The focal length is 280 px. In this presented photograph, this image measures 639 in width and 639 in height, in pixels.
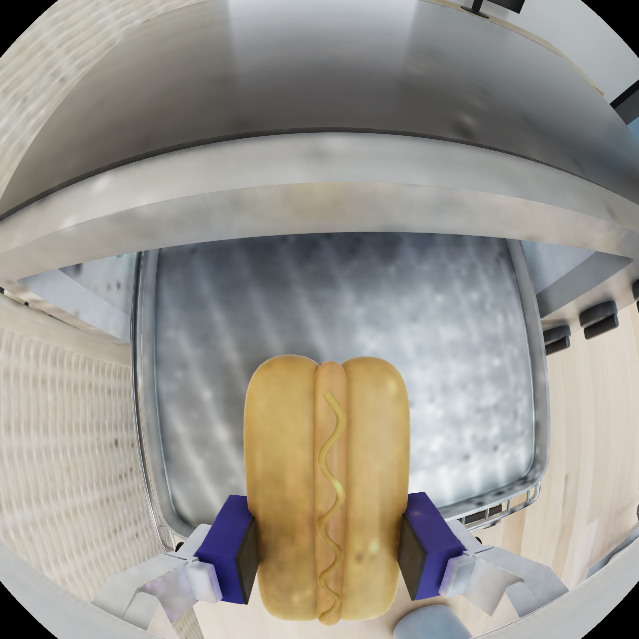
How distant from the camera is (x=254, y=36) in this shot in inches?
2.94

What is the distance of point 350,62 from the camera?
0.067m

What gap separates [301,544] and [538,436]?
172mm

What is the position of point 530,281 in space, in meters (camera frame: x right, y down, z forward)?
(0.142, -0.026, 0.154)

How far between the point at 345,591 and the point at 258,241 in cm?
17.6

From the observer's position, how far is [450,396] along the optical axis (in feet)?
0.494

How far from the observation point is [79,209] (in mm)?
53

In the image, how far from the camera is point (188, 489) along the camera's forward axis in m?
0.136

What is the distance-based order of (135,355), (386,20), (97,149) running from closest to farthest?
(97,149)
(386,20)
(135,355)

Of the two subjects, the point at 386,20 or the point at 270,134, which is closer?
the point at 270,134

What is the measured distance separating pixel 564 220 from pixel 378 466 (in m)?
0.092

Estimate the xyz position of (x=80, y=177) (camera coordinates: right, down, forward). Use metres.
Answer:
(-0.070, -0.041, 0.055)

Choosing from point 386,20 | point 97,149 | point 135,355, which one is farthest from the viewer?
point 135,355

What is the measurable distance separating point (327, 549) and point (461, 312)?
14.7 cm

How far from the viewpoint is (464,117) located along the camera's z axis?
2.39 inches

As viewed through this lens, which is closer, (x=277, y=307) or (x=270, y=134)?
(x=270, y=134)

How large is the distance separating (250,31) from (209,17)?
2.37 inches

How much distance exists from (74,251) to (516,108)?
158 millimetres

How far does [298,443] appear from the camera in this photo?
0.073m

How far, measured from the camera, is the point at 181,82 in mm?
64

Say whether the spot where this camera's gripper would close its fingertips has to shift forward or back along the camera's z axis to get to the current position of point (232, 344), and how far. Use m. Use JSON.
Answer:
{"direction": "forward", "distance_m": 0.071}

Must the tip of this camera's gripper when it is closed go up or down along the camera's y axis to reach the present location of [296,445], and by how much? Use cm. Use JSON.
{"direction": "up", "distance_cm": 3.5}

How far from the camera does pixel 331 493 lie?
0.221 feet

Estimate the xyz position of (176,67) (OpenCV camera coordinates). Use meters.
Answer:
(-0.055, -0.097, 0.069)

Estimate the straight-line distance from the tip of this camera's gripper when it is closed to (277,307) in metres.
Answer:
0.110

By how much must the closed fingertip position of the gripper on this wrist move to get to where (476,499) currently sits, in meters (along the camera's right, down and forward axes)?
(0.095, 0.043, 0.052)

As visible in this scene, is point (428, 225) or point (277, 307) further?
point (277, 307)
